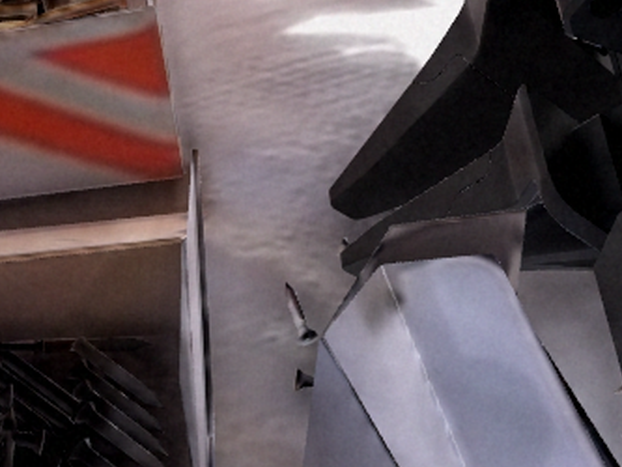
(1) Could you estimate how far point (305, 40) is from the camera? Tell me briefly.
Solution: In camera coordinates, point (305, 40) has a depth of 45.3 centimeters.
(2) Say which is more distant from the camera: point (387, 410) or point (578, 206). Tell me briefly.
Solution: When point (387, 410) and point (578, 206) are compared by camera distance, the farther is point (578, 206).
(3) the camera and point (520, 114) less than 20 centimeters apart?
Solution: no
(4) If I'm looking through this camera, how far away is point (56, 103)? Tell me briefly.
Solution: Relative to the camera, point (56, 103) sits at a depth of 40.0 centimeters.
